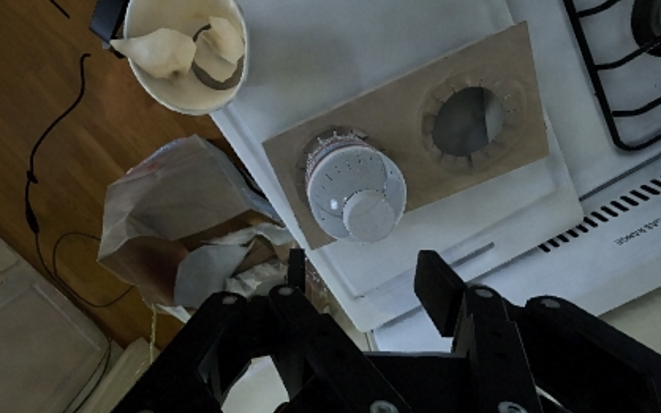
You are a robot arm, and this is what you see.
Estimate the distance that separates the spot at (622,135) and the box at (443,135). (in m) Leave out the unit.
0.246
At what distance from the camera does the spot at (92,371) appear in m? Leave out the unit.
1.266
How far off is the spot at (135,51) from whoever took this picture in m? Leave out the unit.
0.241
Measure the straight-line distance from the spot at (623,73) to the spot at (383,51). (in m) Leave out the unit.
0.295
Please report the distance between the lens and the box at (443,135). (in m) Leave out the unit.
0.392
